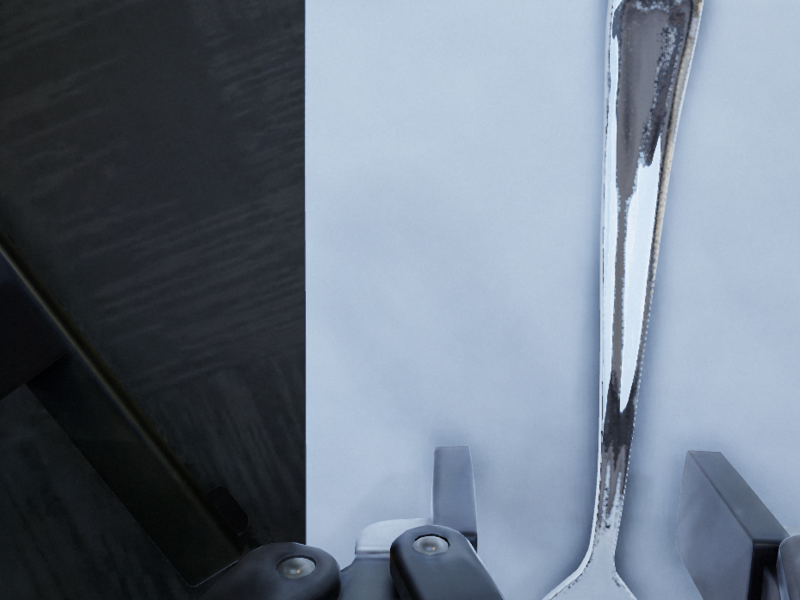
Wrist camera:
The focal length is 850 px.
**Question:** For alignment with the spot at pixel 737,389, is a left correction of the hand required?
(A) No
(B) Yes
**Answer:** A

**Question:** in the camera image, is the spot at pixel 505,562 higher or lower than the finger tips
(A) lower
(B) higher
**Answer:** A

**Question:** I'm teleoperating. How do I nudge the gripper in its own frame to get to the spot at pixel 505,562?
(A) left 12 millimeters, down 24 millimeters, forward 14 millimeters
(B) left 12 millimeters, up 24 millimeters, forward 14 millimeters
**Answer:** A

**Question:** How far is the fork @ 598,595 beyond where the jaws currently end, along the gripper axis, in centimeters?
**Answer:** 1.0 centimeters

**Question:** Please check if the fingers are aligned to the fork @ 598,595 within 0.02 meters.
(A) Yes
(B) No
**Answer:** B

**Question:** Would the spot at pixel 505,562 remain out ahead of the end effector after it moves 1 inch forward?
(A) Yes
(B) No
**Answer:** B

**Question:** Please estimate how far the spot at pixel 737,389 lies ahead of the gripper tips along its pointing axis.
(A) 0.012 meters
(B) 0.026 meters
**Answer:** A

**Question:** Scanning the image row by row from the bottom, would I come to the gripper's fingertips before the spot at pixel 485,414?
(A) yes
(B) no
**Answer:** A

